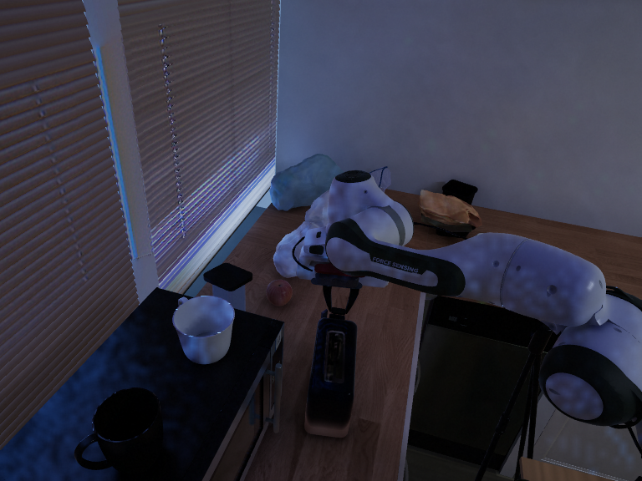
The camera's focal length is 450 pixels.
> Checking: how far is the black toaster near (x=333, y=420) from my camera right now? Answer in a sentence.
The black toaster near (x=333, y=420) is at a depth of 0.95 m.
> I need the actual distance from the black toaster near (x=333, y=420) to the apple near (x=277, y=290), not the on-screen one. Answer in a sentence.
Measured in 3D, the distance from the black toaster near (x=333, y=420) to the apple near (x=277, y=290) is 0.44 m.
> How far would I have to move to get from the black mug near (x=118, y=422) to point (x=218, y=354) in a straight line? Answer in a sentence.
The black mug near (x=118, y=422) and point (x=218, y=354) are 0.19 m apart.
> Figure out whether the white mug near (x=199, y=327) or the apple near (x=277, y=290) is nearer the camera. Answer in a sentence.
Of the white mug near (x=199, y=327) and the apple near (x=277, y=290), the one nearer the lens is the white mug.
